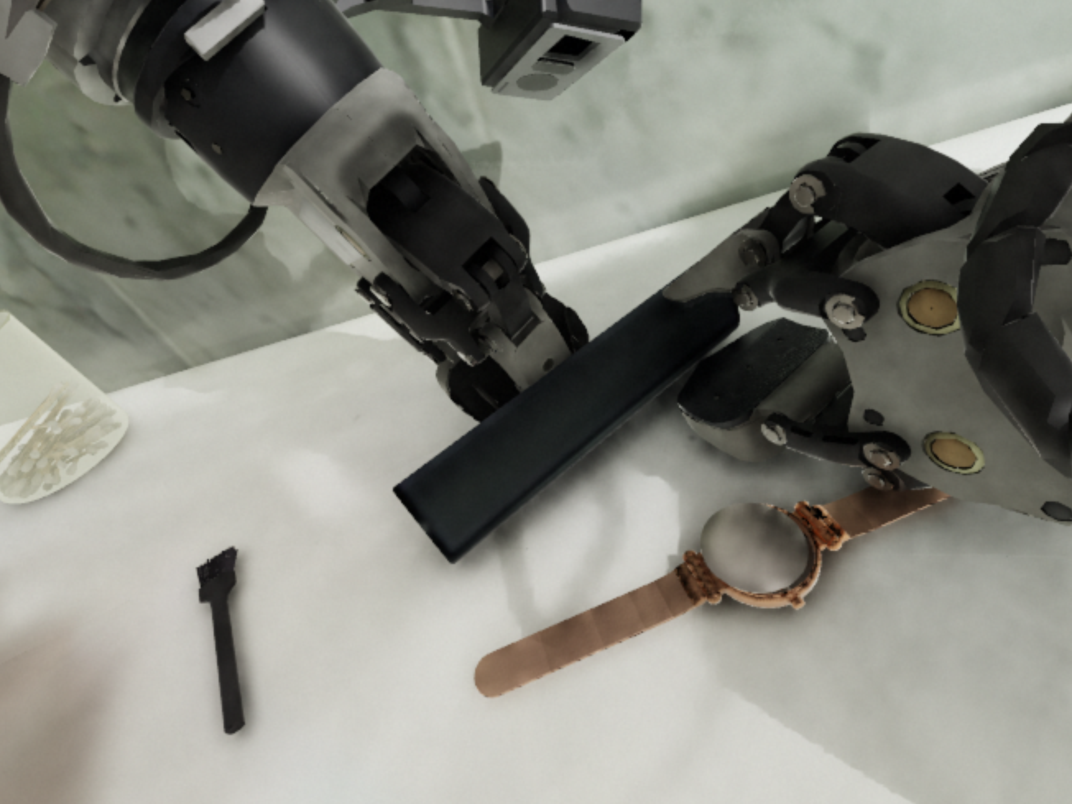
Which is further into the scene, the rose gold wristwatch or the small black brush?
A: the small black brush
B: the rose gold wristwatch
A
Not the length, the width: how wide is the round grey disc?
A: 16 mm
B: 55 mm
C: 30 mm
C
